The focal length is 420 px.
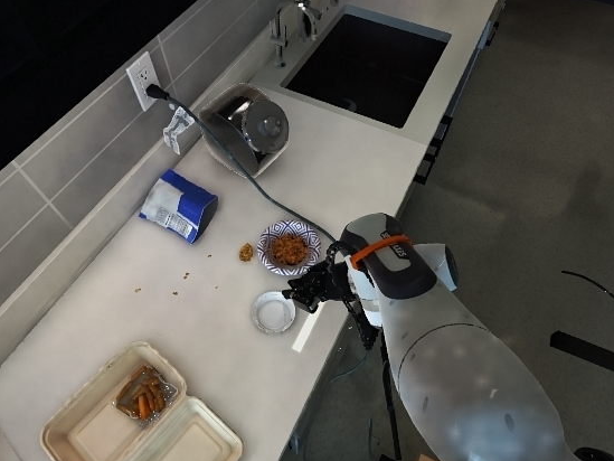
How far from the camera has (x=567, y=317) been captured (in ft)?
6.002

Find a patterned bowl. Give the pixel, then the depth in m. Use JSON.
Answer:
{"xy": [295, 252], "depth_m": 0.984}

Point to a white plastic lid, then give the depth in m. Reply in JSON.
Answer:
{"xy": [274, 304], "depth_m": 0.924}

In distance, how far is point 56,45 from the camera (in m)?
0.343

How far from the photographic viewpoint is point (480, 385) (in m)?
0.303

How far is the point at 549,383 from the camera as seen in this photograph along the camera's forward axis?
1681 millimetres

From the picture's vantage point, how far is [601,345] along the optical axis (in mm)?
1767

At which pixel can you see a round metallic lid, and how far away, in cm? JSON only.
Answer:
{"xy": [267, 130], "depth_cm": 97.1}

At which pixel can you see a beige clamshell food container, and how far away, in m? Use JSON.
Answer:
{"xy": [109, 451], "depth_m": 0.766}

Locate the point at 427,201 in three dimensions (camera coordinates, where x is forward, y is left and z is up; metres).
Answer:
(2.145, -0.621, 0.147)

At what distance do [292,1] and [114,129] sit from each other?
622mm

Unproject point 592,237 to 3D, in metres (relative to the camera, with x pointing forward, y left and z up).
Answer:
(2.046, -1.393, -0.035)

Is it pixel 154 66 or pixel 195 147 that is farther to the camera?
pixel 195 147

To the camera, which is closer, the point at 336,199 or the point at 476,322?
the point at 476,322

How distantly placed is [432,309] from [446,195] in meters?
1.875

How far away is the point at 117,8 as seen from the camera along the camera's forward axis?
0.382 metres

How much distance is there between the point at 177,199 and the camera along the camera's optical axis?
39.75 inches

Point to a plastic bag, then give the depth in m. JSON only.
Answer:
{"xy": [141, 384], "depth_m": 0.799}

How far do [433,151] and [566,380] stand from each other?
1.274 metres

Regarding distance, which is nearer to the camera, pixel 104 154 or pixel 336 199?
pixel 104 154

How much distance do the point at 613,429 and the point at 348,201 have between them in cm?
144.2

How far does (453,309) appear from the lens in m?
0.412
